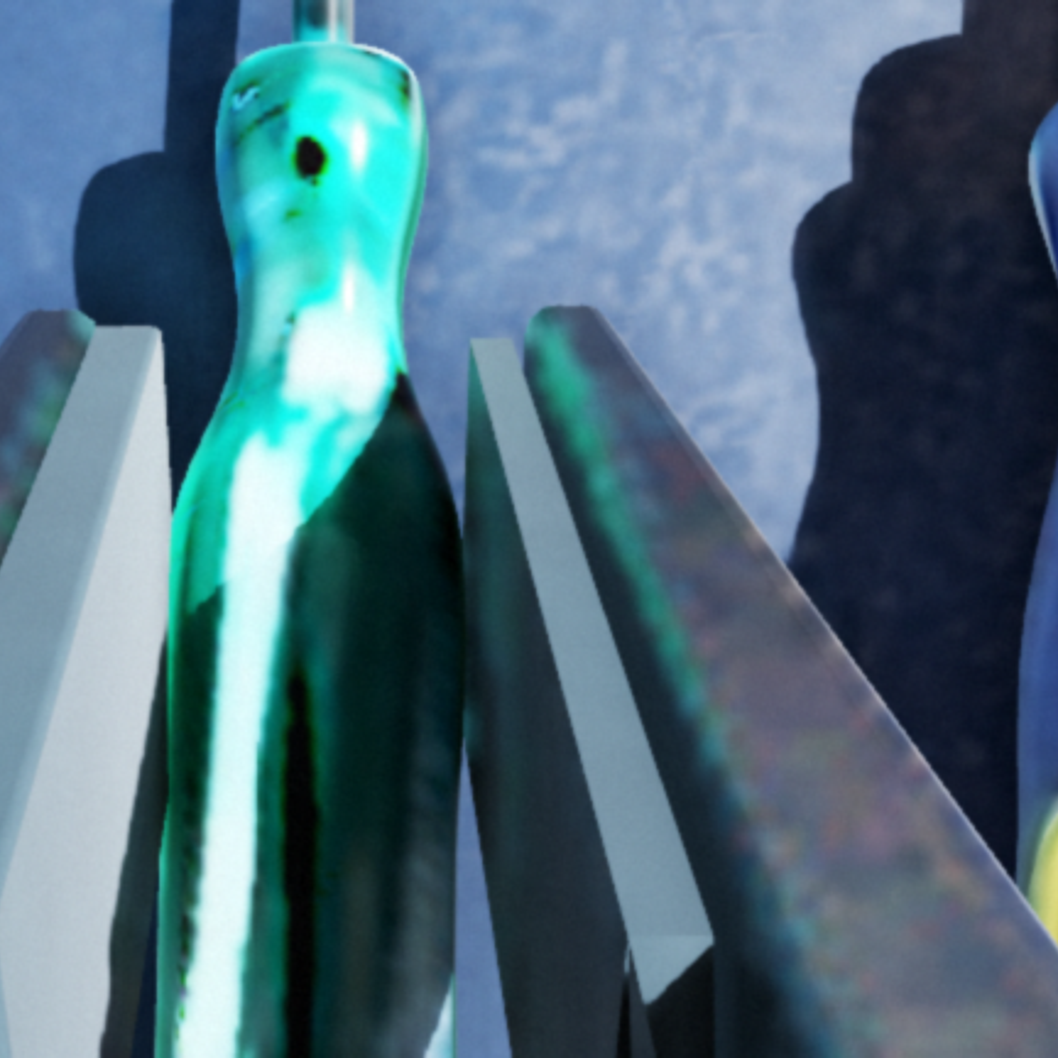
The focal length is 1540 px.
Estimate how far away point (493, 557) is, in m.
0.064
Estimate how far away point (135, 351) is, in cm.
7.0
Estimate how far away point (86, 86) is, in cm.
9.0
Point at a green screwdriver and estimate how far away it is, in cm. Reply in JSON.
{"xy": [295, 495], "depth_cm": 7.2}
